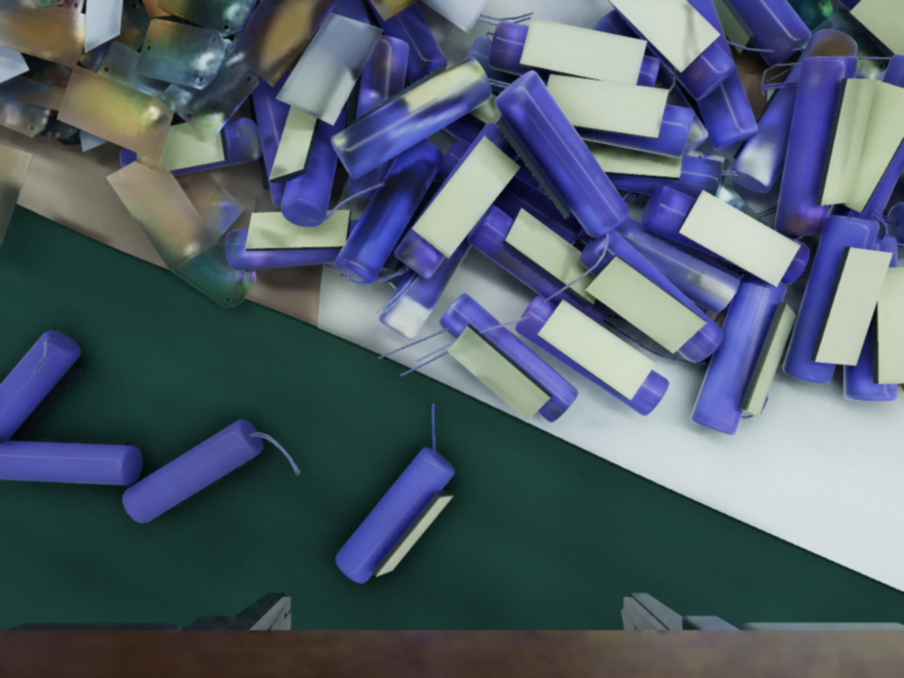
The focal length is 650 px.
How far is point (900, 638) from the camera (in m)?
0.088
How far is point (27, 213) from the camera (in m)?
0.329
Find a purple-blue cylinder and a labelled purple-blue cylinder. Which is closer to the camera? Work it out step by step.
Purple-blue cylinder: pixel (51, 359), depth ≈ 30.4 cm
Labelled purple-blue cylinder: pixel (638, 297), depth ≈ 25.6 cm
Compare the depths: 25.6 < 30.4
Answer: labelled purple-blue cylinder
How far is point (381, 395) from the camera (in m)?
0.308
